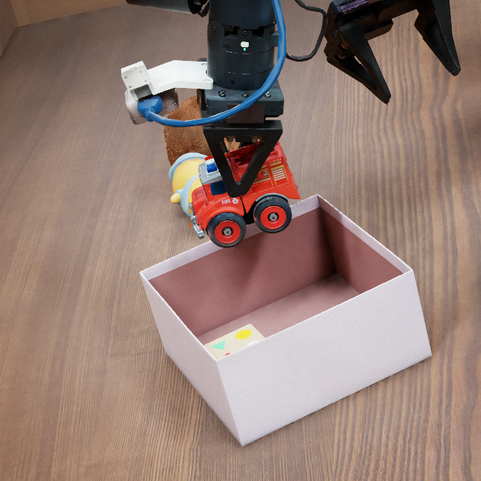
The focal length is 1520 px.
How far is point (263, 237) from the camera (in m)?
1.44
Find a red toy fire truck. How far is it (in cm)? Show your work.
Position in the image: (216, 204)
Edges: (189, 208), (296, 184)
Apparent size = √((296 − 189)² + (208 − 184)²) = 110 px
Physical size ≈ 9.9 cm
Distance = focal length × physical size ÷ apparent size = 1520 × 9.9 ÷ 110 = 136.8 cm
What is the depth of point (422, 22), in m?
1.46
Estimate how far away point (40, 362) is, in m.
1.49
